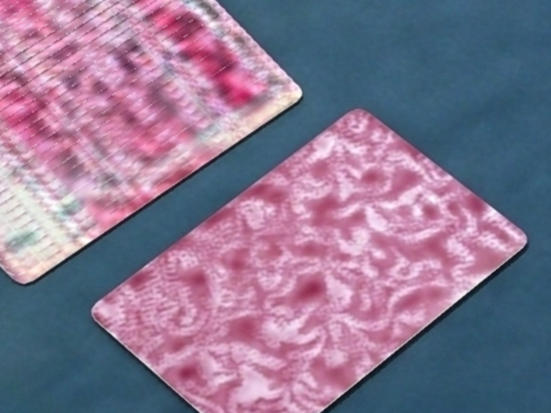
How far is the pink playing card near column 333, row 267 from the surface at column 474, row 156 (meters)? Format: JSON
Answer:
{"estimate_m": 0.047}
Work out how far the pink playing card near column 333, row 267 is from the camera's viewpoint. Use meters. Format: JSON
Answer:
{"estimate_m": 0.614}
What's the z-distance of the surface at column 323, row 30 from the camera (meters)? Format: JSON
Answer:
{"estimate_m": 0.661}
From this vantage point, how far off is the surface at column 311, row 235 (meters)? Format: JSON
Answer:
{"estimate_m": 0.620}
